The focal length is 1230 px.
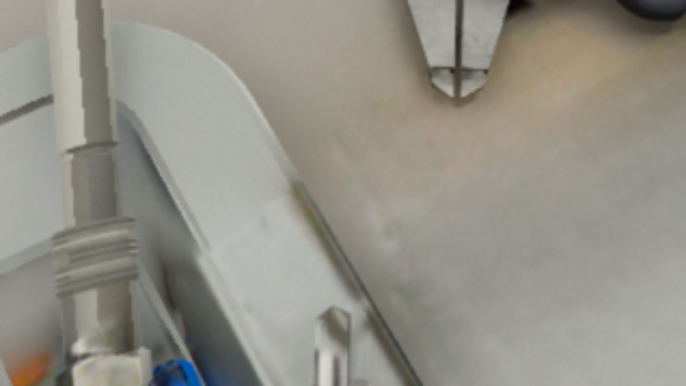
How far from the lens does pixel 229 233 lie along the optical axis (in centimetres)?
25.4

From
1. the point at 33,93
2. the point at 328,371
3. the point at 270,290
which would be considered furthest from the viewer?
the point at 33,93

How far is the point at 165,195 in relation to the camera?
261 mm

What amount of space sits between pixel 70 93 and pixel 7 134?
0.93 inches

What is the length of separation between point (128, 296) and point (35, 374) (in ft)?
0.13

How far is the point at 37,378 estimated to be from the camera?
0.28 metres

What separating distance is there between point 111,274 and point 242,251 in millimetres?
27

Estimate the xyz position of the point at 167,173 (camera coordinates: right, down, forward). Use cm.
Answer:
(-3.7, -0.4, 26.1)

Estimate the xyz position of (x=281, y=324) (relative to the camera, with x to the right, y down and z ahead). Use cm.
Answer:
(-1.2, 2.6, 24.6)

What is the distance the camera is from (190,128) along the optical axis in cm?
26.5

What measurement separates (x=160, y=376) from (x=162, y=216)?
3.5 cm

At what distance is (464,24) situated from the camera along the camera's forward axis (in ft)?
1.03

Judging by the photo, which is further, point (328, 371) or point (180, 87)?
point (180, 87)

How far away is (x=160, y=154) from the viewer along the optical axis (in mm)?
263

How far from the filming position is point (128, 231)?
0.839 feet

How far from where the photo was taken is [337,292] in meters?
0.25

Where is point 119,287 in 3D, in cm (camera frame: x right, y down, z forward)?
(-4.6, 2.0, 25.3)

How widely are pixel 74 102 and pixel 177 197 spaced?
1.13 inches

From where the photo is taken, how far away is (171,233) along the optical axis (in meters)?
0.27

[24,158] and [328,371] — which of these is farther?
[24,158]

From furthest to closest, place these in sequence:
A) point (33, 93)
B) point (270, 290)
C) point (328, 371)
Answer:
point (33, 93) → point (270, 290) → point (328, 371)

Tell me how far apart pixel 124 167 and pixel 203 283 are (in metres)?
0.04
